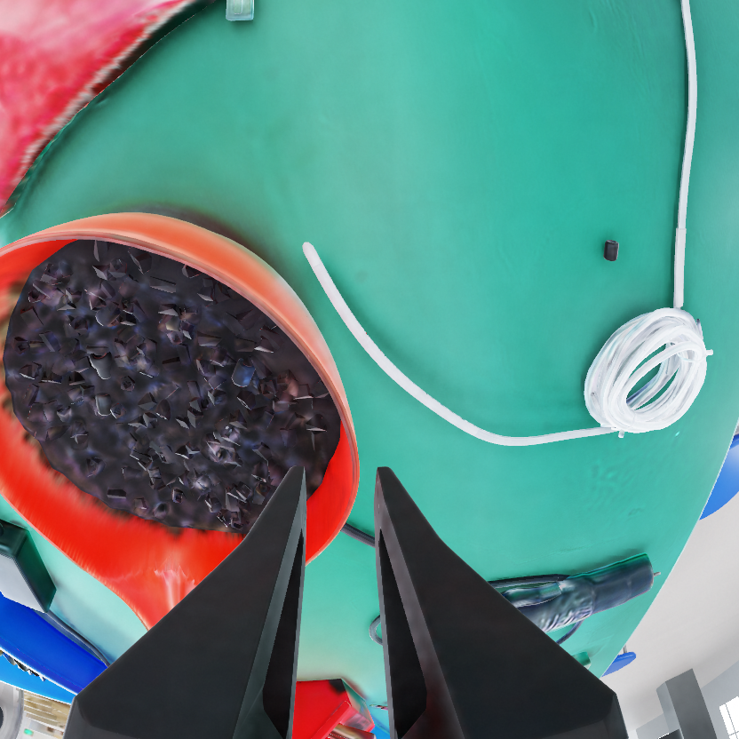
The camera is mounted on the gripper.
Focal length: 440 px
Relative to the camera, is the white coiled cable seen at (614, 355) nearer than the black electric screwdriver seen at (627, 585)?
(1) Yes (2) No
(1) Yes
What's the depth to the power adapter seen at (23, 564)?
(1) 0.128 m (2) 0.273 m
(2) 0.273 m
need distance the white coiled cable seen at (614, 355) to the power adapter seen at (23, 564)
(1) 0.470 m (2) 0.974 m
(1) 0.470 m
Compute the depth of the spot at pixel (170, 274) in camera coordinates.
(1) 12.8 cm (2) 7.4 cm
(1) 12.8 cm
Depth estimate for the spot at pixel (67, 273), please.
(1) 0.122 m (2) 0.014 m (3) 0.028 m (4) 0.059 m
(1) 0.122 m
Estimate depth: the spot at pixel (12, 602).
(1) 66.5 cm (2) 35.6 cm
(2) 35.6 cm
